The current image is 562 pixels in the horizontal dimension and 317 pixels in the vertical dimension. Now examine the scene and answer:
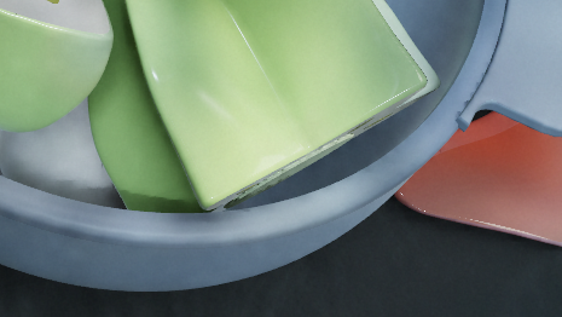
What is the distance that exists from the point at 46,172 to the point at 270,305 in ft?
0.161

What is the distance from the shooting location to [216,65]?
0.217 m

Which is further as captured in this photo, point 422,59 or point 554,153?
point 554,153

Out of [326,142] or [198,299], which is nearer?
[326,142]

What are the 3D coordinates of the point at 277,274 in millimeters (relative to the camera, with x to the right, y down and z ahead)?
(-1, 20, 273)

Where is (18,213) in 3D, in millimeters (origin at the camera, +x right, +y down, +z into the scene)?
(-36, 7, 209)

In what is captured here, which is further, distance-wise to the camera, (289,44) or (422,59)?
(422,59)

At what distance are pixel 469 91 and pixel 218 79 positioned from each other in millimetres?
42

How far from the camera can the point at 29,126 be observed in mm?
242

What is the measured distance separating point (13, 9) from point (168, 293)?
6.5 centimetres

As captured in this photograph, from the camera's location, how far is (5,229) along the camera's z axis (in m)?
0.215

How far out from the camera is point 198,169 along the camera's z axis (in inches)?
8.29

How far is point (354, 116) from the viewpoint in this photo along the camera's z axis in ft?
0.709

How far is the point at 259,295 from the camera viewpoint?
270 mm

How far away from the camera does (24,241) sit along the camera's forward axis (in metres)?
0.217

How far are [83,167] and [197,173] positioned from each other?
0.123 feet

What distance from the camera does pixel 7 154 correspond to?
0.824 ft
